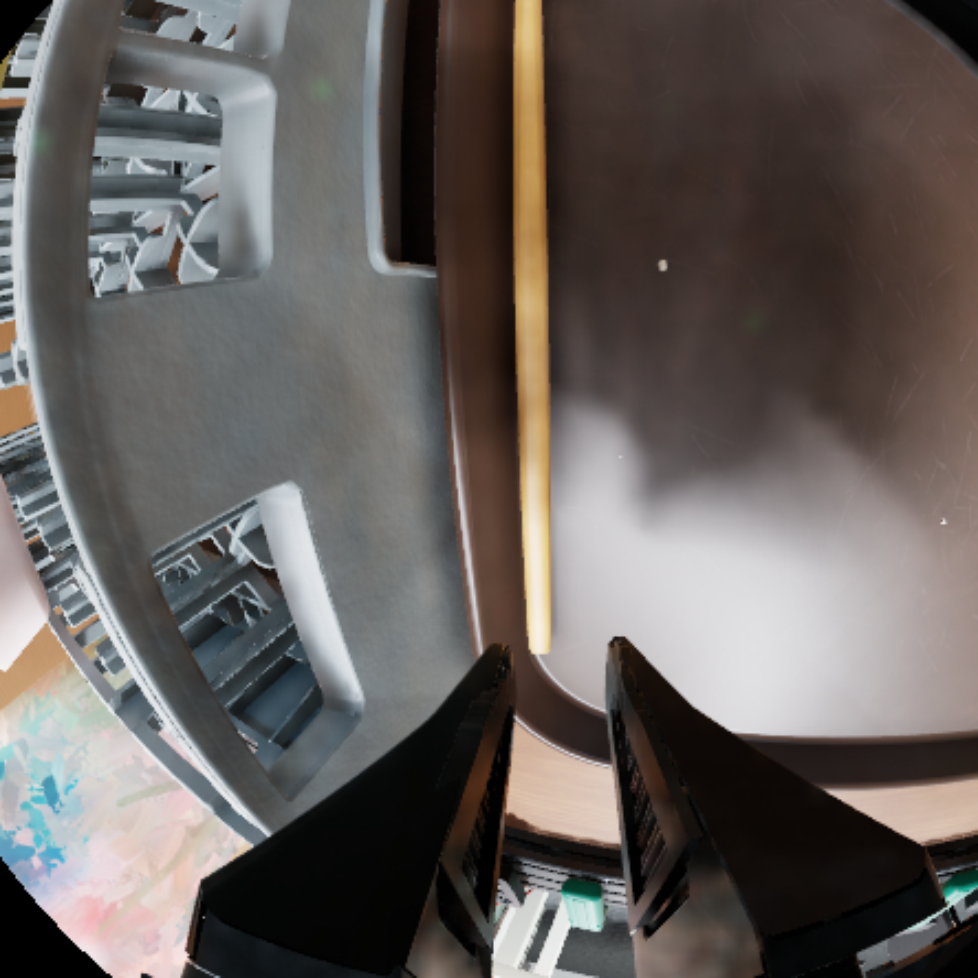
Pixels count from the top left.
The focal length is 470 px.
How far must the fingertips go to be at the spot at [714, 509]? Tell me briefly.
Right now, the spot at [714, 509] is 5.2 centimeters from the gripper tips.
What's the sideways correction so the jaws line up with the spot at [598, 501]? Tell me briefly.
Taken left-right from the claw, the spot at [598, 501] is located 1.0 centimeters to the right.
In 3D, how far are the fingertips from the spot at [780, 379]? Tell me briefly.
The straight-line distance between the gripper tips and the spot at [780, 379] is 7.9 centimeters.
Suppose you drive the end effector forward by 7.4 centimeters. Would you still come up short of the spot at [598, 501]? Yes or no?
no
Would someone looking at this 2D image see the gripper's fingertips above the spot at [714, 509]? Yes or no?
No.
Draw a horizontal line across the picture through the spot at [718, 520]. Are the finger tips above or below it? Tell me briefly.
In the picture, the finger tips are below the spot at [718, 520].
